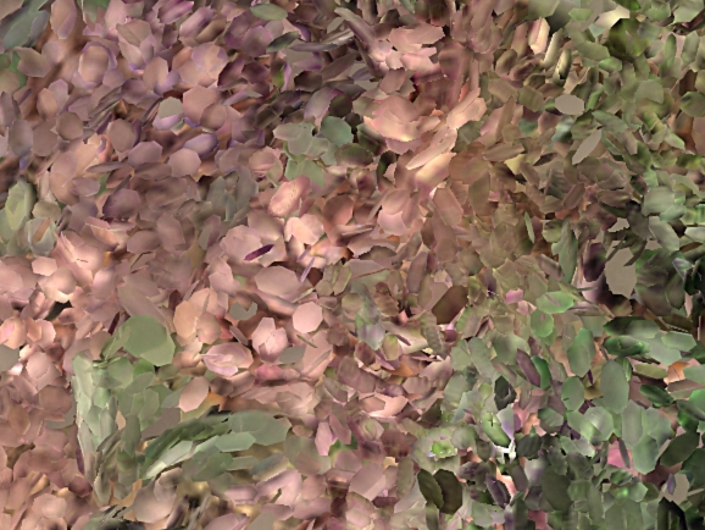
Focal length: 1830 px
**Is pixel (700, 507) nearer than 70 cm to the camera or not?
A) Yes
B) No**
A

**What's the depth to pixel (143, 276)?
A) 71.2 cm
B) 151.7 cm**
A

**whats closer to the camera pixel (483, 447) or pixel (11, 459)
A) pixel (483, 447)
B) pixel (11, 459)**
A

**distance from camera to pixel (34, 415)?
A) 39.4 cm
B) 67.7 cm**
B

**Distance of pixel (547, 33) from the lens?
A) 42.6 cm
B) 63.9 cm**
B

